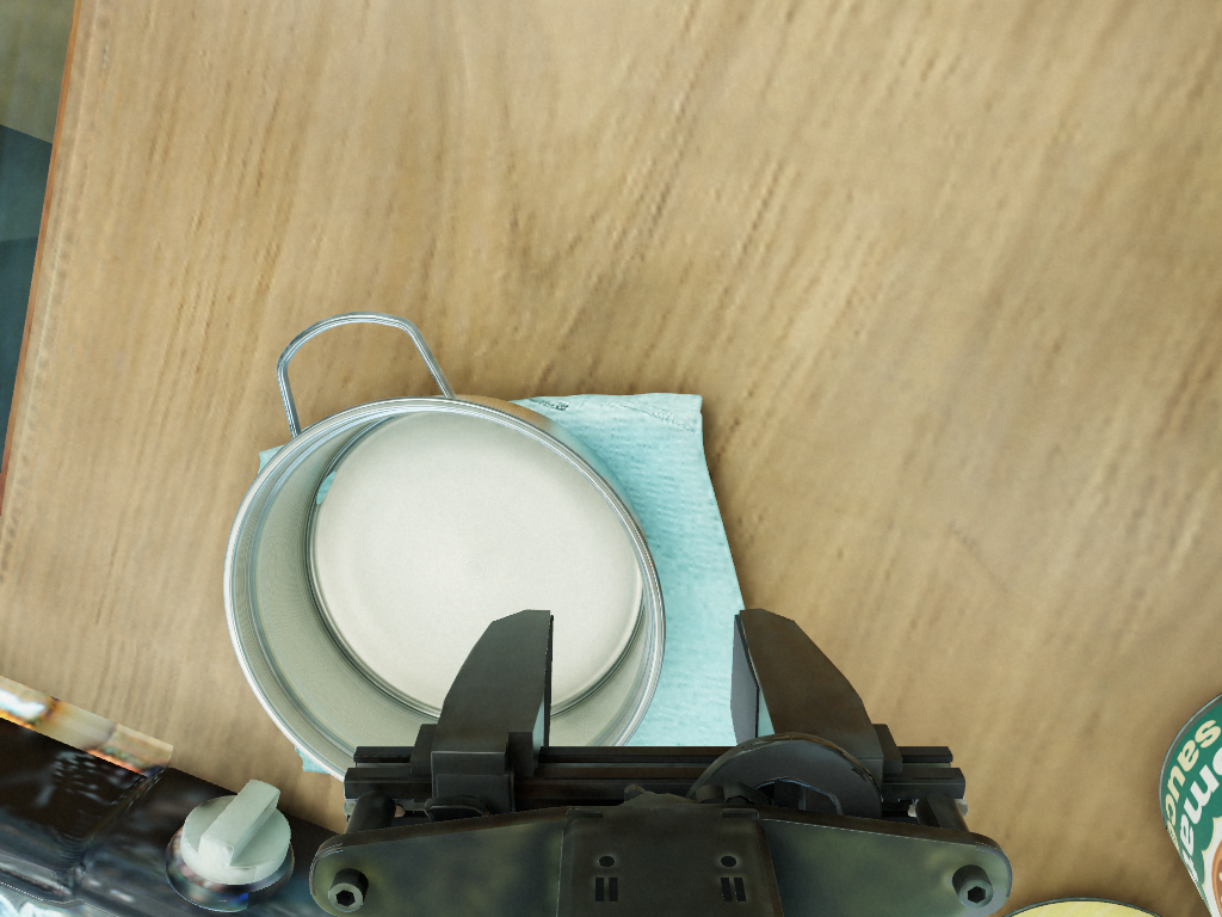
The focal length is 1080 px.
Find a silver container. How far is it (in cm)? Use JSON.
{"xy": [456, 485], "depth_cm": 25.9}
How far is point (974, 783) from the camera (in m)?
0.27
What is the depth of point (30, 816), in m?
0.28
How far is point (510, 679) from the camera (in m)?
0.19
